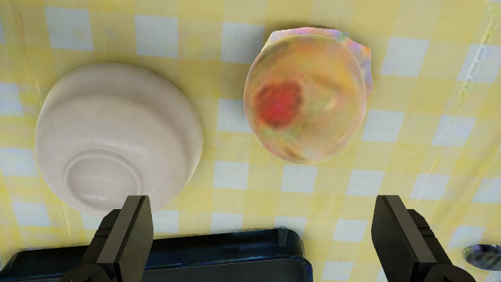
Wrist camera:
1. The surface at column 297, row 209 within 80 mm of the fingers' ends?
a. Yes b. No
b
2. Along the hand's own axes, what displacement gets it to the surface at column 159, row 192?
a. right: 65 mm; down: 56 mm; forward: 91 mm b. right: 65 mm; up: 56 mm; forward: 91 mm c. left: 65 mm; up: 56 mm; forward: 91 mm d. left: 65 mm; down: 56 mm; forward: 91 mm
d
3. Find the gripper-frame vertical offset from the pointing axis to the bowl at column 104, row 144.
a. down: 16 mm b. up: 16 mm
a
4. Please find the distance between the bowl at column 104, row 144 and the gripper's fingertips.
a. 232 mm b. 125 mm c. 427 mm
b
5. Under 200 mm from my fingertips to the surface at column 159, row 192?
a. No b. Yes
b
